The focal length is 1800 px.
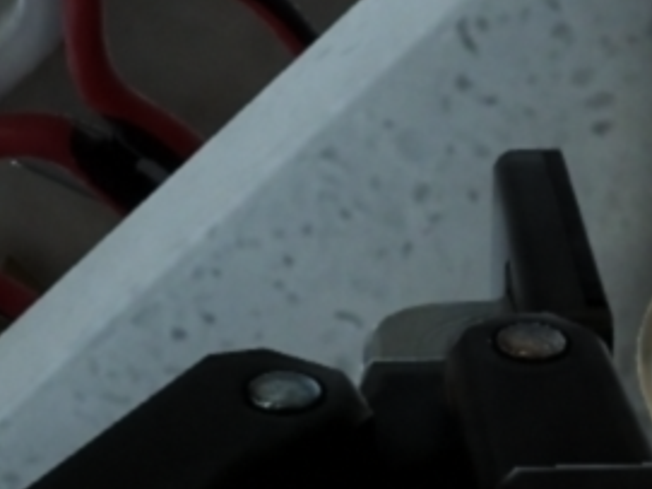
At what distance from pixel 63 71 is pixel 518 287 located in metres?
0.279

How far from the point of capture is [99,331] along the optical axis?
26.4 centimetres

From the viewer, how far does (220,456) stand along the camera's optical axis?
0.115 metres

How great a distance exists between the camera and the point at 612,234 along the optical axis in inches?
10.08

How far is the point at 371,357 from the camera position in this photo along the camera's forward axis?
0.138 metres

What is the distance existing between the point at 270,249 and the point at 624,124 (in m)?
0.053

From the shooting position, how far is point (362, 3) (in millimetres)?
279

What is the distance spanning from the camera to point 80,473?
113 mm

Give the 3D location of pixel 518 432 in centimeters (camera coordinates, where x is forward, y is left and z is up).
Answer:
(11.7, -1.3, -1.2)

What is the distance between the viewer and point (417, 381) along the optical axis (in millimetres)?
134

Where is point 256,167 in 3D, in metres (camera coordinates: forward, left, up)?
(0.257, 0.010, 0.011)

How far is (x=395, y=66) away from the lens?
246 millimetres
